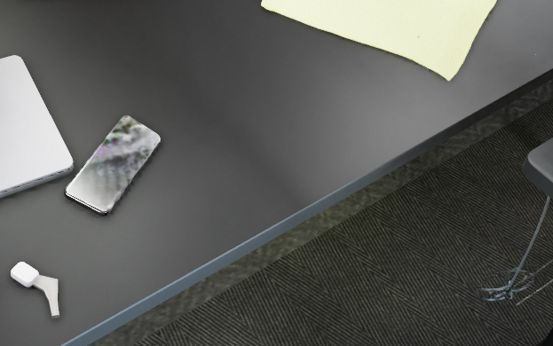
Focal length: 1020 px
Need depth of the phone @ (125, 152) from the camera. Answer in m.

1.3

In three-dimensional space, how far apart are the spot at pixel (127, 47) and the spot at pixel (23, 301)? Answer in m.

0.4

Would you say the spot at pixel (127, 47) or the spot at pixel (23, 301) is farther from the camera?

spot at pixel (127, 47)

